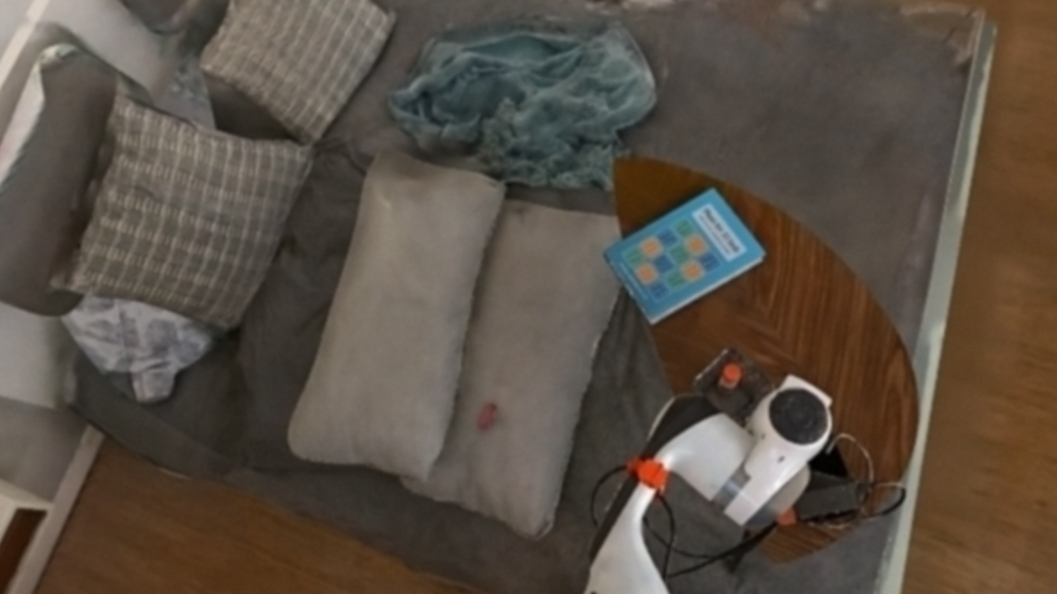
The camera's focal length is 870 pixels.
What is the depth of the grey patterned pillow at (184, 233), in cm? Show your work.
Physical span ≈ 45.5 cm
Edge pixels: (164, 309), (212, 128)
Span in the image = √((212 − 164)² + (309 − 128)²) = 187 px
Distance = focal length × physical span / span in the image = 870 × 45.5 / 187 = 211.7 cm
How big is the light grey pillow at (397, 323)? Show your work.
Physical span ≈ 73.3 cm
Edge pixels: (359, 463), (442, 166)
Span in the image = √((442 − 359)² + (463 − 166)²) = 308 px
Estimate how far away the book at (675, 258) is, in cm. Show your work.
Physical span ≈ 24.2 cm
Edge pixels: (626, 288), (741, 221)
Span in the image = √((741 − 626)² + (288 − 221)²) = 133 px
Distance = focal length × physical span / span in the image = 870 × 24.2 / 133 = 158.3 cm
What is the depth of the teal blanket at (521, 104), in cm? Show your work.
Physical span ≈ 72.0 cm
Edge pixels: (388, 102), (654, 107)
Span in the image = √((654 − 388)² + (107 − 102)²) = 266 px
Distance = focal length × physical span / span in the image = 870 × 72.0 / 266 = 235.5 cm
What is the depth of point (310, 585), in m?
2.508
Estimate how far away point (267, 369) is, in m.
2.212
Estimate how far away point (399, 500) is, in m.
2.051
